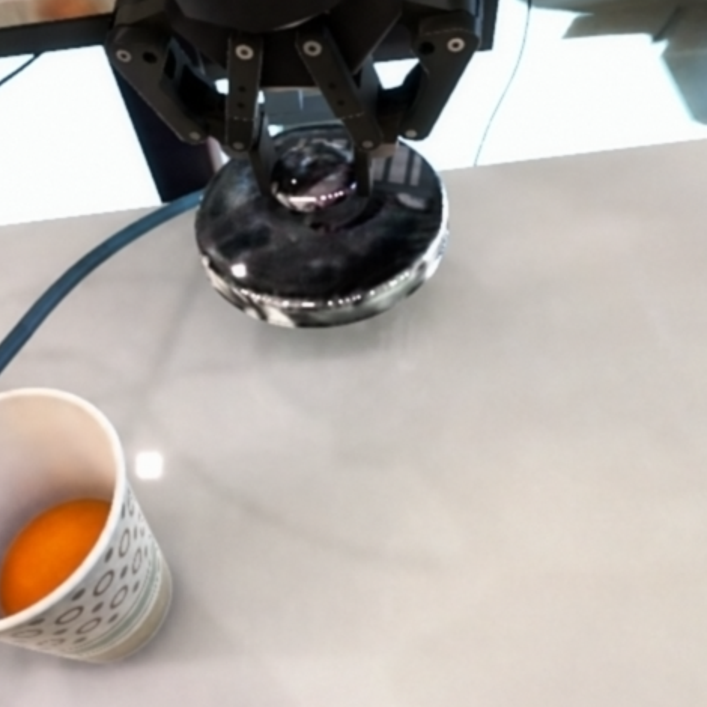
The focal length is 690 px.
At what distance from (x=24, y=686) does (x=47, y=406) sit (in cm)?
13.9

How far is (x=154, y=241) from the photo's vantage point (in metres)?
0.45

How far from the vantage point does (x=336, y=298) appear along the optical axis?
32.1 centimetres

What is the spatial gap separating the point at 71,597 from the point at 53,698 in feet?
0.38

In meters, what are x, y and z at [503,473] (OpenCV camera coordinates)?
(0.071, 0.058, 0.339)

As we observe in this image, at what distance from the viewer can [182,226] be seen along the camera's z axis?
452 millimetres

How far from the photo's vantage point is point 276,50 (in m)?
0.26

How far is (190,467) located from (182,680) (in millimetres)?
104

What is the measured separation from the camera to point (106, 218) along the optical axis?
18.14 inches

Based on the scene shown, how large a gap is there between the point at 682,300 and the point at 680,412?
0.238 feet

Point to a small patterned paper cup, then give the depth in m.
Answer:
[2, 446], 0.256 m

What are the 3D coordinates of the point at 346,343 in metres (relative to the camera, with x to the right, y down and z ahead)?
(-0.005, -0.005, 0.389)

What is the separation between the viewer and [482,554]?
0.32m

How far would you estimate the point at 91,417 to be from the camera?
238mm

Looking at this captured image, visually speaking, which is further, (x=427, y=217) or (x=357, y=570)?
(x=427, y=217)

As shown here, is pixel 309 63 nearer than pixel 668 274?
Yes

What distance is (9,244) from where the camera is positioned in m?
0.45

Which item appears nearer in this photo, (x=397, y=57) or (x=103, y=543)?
(x=103, y=543)
